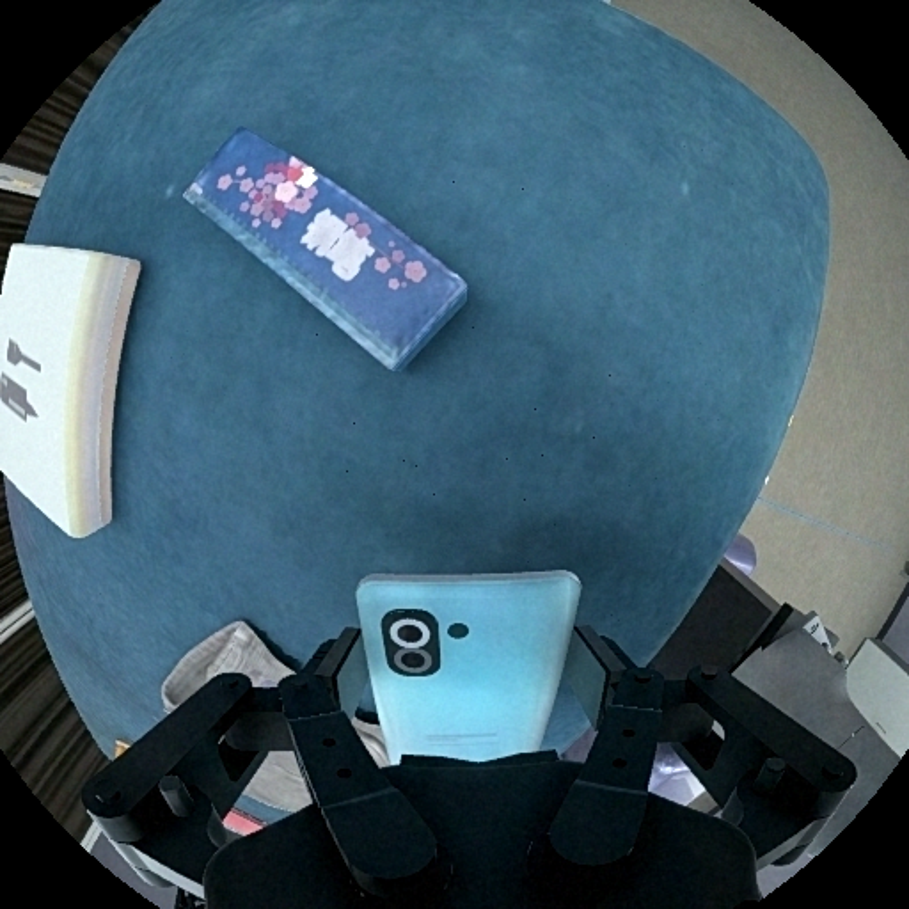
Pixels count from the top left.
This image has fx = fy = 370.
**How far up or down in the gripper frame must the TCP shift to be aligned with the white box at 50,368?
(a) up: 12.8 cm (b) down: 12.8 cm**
a

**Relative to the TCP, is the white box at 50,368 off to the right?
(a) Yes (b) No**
b

